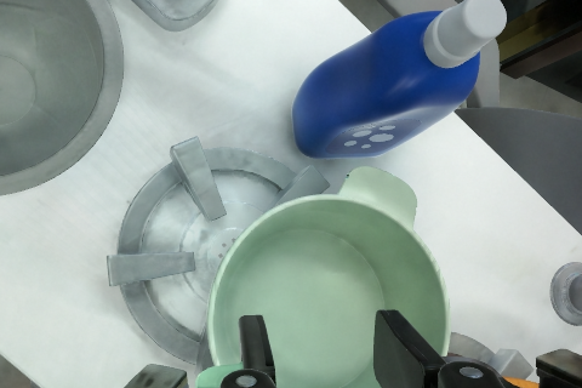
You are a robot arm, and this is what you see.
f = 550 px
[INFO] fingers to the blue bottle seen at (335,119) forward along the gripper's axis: 5.7 inches
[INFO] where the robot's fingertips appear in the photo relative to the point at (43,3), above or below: below
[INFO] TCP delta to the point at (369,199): 1.8 inches to the right; 0.9 inches up; 4.2 inches forward
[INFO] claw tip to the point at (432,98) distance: 6.2 inches
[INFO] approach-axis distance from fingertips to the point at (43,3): 9.0 inches
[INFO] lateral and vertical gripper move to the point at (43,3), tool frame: 5.5 inches to the left; 5.2 inches up
